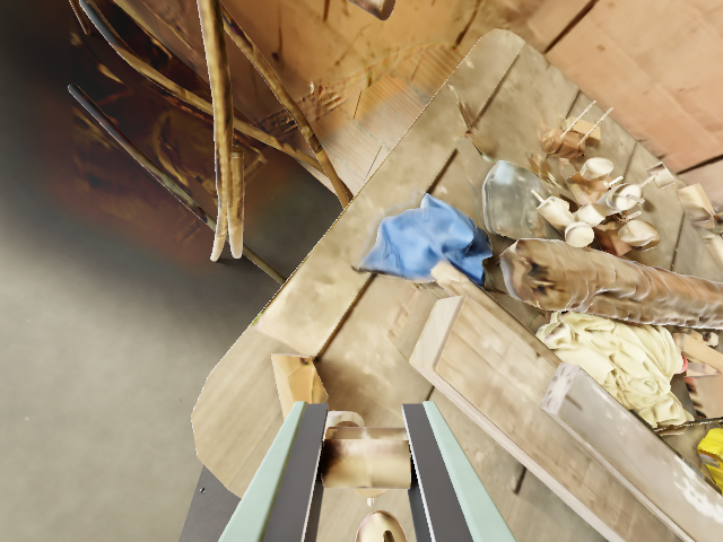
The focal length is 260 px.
the spot at (386, 401) distance from viewpoint (centimeters): 21.6
the blue cloth seen at (441, 243) z distance from camera (centimeters): 23.6
distant one of the spot at (305, 233), the weathered wooden strip seen at (607, 434): spot at (305, 233)
camera-to-weathered board seen at (498, 382) distance (centimeters): 19.3
the rough brown log seen at (571, 285) distance from lens (centimeters): 22.0
the spot at (519, 70) depth value (centimeters): 34.8
